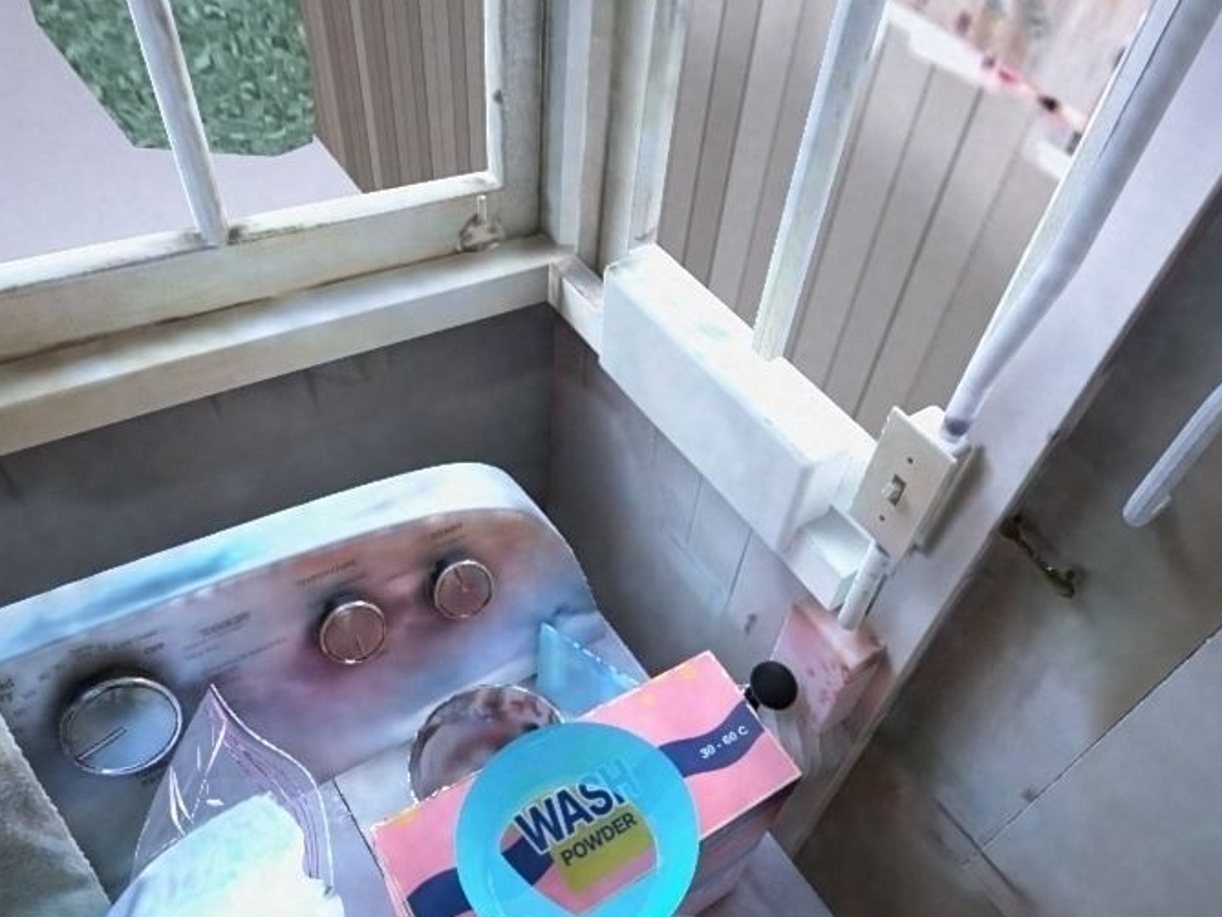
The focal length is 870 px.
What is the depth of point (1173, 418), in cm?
47.6
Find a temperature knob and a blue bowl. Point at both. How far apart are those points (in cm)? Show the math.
Temperature knob: at (359, 621), depth ≈ 64.0 cm
Blue bowl: at (664, 811), depth ≈ 47.3 cm
Offset in the image plane ≈ 25.1 cm
Depth offset = 64.0 - 47.3 = 16.7 cm
Distance = sqrt(offset in the image plane^2 + depth offset^2) = sqrt(25.1^2 + 16.7^2) = 30.1 cm
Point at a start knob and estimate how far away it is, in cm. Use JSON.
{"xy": [463, 597], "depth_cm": 68.4}
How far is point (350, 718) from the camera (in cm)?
67.9
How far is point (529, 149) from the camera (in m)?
0.830
